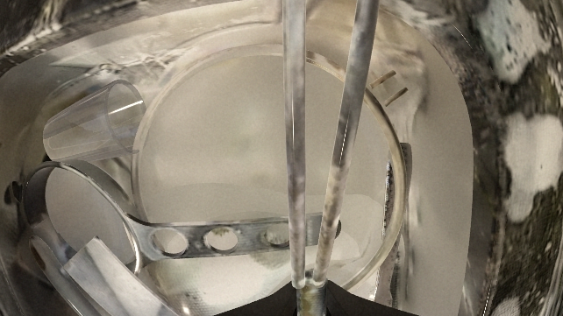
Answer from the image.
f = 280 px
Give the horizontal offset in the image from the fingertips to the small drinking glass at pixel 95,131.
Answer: 13.2 centimetres to the left
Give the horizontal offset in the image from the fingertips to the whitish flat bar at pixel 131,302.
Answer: 13.5 centimetres to the left
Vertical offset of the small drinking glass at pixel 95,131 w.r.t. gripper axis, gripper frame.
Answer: 7.7 centimetres up
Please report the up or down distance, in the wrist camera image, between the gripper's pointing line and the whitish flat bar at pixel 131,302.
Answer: 5.2 centimetres down
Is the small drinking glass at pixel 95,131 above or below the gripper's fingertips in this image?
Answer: above
